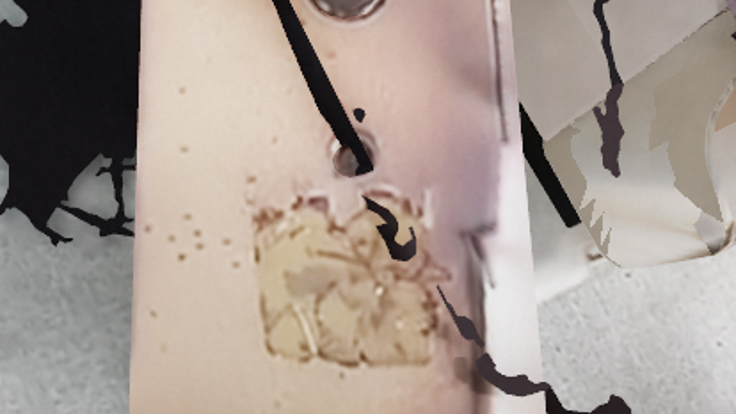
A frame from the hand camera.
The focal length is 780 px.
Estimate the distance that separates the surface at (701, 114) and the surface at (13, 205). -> 20.3 cm
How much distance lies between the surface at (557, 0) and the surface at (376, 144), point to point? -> 10.3 cm
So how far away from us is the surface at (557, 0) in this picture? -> 24.4 cm
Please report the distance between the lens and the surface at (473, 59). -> 17.7 cm
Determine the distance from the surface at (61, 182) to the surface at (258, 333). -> 13.5 cm
